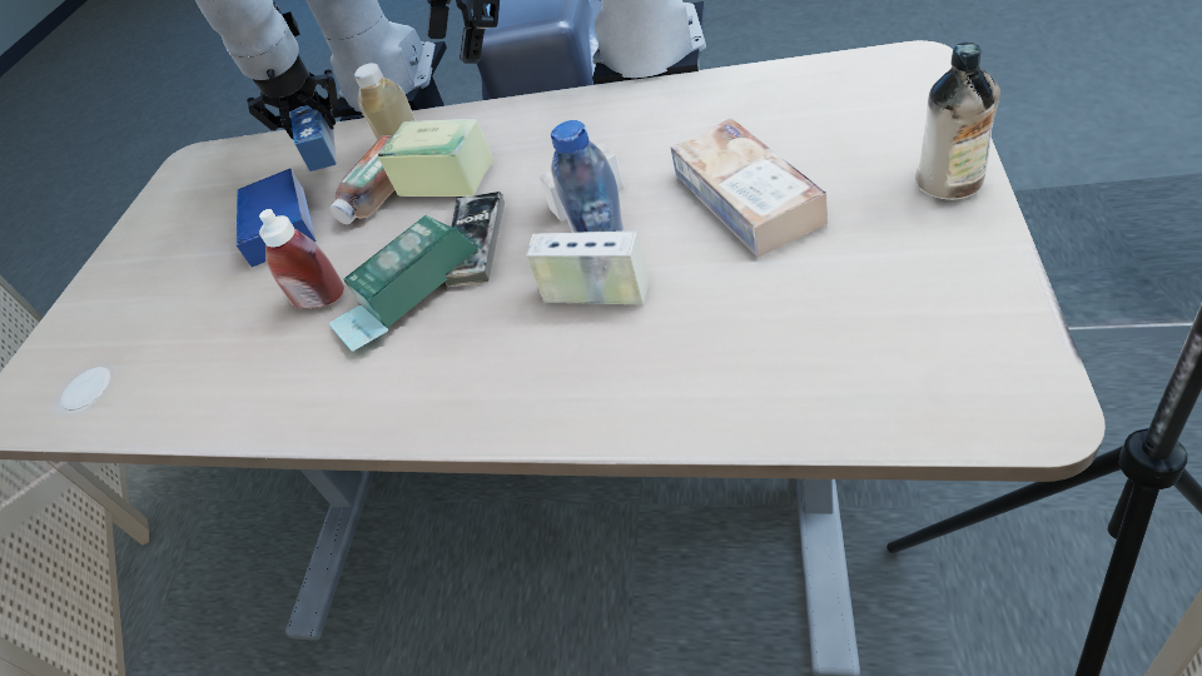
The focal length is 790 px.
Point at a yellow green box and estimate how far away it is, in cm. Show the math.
Location: (452, 160)
Edges: (378, 157), (491, 157)
Apparent size = 491 - 378 = 113 px
Physical size ≈ 17.0 cm
Distance = focal length * physical size / apparent size = 790 * 17.0 / 113 = 118.8 cm
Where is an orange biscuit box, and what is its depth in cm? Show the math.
Location: (733, 169)
Edges: (717, 216), (778, 155)
Apparent size = sqrt((778 - 717)^2 + (216 - 155)^2) = 86 px
Physical size ≈ 10.5 cm
Distance = focal length * physical size / apparent size = 790 * 10.5 / 86 = 96.5 cm
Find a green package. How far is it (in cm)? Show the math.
Location: (390, 292)
Edges: (334, 330), (454, 228)
Apparent size = sqrt((454 - 334)^2 + (330 - 228)^2) = 157 px
Physical size ≈ 20.5 cm
Distance = focal length * physical size / apparent size = 790 * 20.5 / 157 = 103.2 cm
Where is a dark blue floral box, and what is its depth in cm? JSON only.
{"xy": [314, 150], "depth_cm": 119.4}
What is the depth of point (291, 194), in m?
1.225
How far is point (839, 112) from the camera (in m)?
1.079
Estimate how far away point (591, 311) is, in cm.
94.0
